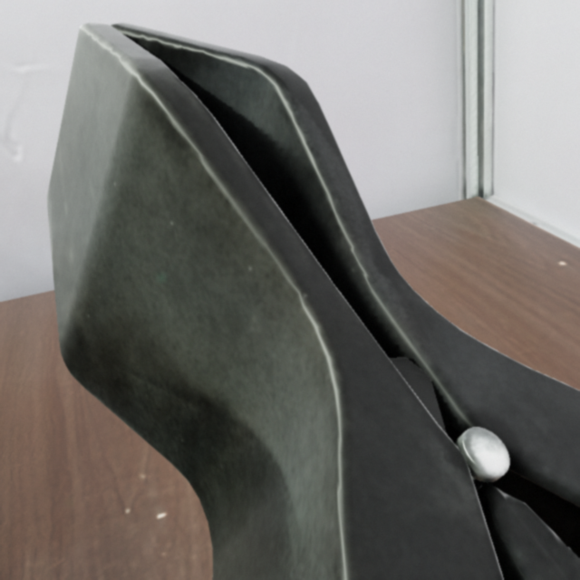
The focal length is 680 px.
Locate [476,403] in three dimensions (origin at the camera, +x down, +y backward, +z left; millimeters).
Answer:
(8, -47, -13)

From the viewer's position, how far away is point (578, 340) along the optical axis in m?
0.49

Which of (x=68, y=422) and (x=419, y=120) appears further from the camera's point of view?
(x=419, y=120)

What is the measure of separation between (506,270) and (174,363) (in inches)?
23.01

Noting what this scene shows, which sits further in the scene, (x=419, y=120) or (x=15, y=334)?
(x=419, y=120)

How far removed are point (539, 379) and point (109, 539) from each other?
14.26 inches

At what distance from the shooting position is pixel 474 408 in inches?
1.85

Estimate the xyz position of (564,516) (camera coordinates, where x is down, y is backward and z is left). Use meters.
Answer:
(0.020, -0.059, -0.024)

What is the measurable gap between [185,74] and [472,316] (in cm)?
50.4

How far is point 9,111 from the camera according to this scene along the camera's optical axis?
680 millimetres

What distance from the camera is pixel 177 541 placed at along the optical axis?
0.36 meters

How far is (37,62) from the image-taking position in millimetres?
671

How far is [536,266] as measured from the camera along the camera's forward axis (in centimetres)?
60.5

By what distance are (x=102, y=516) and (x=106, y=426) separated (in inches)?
3.47

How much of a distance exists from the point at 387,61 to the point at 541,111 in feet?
0.59

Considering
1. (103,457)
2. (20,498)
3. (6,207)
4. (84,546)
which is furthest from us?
(6,207)

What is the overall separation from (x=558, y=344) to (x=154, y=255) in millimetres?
481

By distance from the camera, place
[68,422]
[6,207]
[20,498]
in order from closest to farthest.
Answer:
[20,498], [68,422], [6,207]

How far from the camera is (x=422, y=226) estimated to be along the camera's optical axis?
2.380 ft

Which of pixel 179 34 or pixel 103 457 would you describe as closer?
pixel 103 457

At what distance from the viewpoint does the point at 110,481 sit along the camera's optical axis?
1.352 ft

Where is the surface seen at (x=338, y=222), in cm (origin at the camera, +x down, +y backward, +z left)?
(-0.5, -5.2, -0.4)

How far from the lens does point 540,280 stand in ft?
1.91
